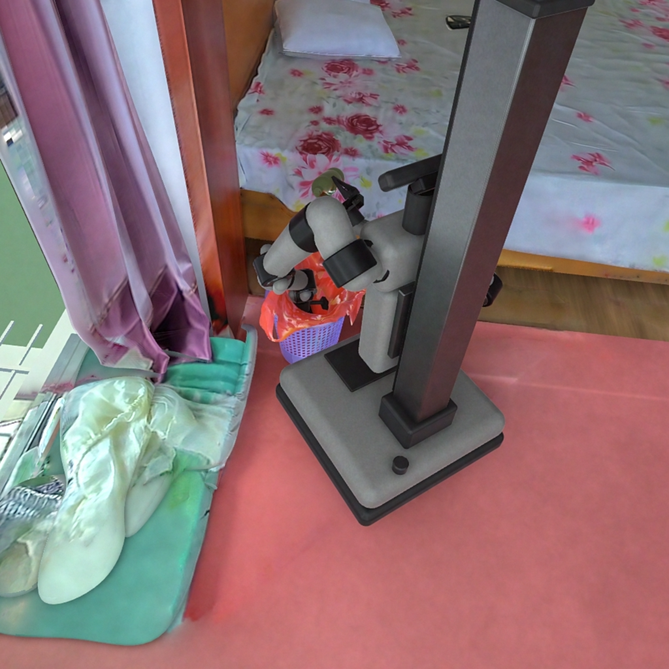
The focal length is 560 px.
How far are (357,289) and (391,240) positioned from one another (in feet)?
0.384

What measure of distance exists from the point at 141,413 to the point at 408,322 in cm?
82.4

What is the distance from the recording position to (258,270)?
51.60 inches

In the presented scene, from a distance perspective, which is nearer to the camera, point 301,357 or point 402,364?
point 402,364

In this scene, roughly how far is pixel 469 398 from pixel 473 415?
2.15 inches

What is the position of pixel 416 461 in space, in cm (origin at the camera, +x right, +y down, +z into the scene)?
(20.6, 31.9, 141.5)

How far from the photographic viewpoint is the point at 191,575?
1397mm

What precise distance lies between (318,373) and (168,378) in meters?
0.474

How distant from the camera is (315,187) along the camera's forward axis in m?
1.540

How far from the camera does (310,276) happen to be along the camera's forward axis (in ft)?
5.218

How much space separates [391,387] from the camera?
1560 mm

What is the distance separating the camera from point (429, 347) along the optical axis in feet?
3.904

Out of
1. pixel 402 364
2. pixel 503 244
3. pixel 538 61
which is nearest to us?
pixel 538 61

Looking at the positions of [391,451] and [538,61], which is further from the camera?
[391,451]

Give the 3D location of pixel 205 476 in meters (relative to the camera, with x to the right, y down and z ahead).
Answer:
(-0.354, 0.390, 1.548)

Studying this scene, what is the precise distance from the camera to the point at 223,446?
5.154 ft

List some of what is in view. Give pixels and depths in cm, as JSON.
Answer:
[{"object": "white pillow", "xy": [341, 33], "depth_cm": 215.1}, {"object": "purple plastic basket", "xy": [290, 355], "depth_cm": 180.9}, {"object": "pale yellow green cloth", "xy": [87, 558], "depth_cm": 132.0}, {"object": "pale crumpled cloth", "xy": [183, 428], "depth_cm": 157.8}]

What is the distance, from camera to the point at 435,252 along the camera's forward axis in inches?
41.01
